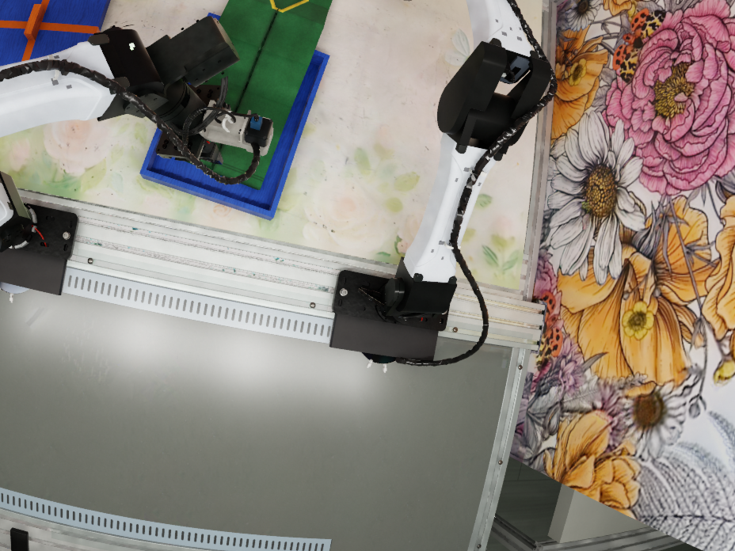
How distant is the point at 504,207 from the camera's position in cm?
90.0

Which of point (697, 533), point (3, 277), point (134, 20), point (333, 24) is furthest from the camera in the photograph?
point (333, 24)

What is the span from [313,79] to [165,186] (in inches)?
11.79

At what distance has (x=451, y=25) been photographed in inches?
34.33

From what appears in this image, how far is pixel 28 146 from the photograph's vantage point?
640 mm

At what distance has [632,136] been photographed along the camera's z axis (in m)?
0.760

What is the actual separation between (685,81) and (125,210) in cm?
91.8

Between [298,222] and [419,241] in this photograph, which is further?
[298,222]

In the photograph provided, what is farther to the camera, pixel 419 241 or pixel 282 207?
pixel 282 207

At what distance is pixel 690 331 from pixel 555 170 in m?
0.478

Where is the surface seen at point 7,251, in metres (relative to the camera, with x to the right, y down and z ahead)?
(-0.545, -0.033, 0.618)

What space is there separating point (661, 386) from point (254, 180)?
68.5cm

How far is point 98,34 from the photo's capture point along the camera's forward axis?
0.374 metres

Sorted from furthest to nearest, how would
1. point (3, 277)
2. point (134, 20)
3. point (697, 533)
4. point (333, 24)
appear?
point (333, 24) > point (134, 20) > point (3, 277) > point (697, 533)

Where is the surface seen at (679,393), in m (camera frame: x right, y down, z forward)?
(0.435, 0.168, 0.590)

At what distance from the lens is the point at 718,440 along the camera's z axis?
20.02 inches

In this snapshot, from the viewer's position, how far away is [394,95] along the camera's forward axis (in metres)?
0.833

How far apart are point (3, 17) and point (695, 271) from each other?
1155 mm

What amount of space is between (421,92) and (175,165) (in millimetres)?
445

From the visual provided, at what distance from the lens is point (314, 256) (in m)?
0.799

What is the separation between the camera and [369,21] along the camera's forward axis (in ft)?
2.687

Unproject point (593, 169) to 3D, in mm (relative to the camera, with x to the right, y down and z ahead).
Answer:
(423, -197, 851)

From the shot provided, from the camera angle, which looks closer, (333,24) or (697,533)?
(697,533)
